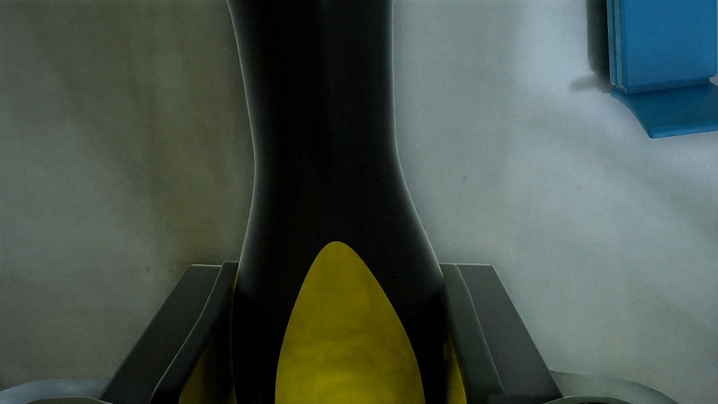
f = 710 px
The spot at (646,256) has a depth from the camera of 11.6 cm.
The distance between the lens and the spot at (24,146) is 11.3 cm.
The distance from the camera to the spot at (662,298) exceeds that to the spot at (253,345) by 4.0 cm.
